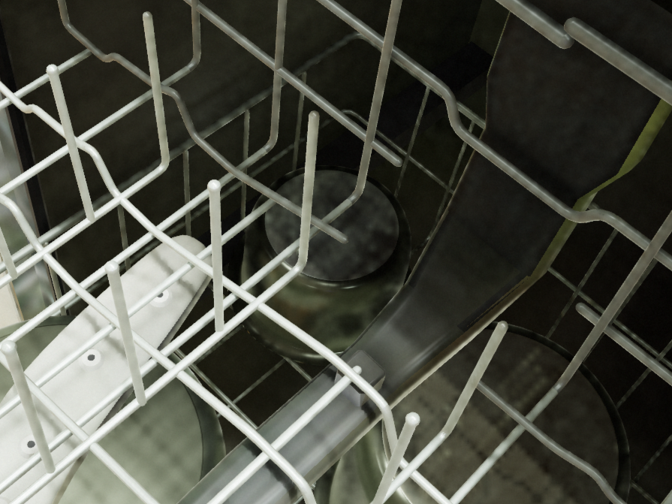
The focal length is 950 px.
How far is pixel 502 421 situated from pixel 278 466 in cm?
27.0

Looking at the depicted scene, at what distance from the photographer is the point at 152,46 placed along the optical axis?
1.187 ft

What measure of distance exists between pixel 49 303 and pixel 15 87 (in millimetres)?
262

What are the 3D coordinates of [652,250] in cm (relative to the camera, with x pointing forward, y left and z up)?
(30.3, -10.0, 0.1)

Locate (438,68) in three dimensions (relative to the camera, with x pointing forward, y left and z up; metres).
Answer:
(0.974, -0.104, 0.187)

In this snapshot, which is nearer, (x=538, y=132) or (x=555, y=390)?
(x=538, y=132)

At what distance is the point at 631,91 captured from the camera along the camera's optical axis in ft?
0.95

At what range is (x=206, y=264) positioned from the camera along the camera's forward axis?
1.265ft

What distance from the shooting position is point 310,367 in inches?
34.69

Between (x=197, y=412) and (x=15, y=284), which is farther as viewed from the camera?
(x=15, y=284)

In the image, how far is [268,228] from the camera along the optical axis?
0.72 metres

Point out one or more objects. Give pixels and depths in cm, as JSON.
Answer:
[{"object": "dishwasher rack", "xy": [549, 140], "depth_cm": 32.5}]

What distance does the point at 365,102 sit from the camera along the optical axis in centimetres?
91.2

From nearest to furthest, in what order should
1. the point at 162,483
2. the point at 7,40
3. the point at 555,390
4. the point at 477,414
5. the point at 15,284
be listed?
the point at 555,390, the point at 7,40, the point at 162,483, the point at 477,414, the point at 15,284

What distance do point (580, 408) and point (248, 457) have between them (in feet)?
1.02

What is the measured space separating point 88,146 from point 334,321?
14.07 inches

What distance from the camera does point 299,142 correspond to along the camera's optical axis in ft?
2.65

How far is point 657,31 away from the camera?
0.27 meters
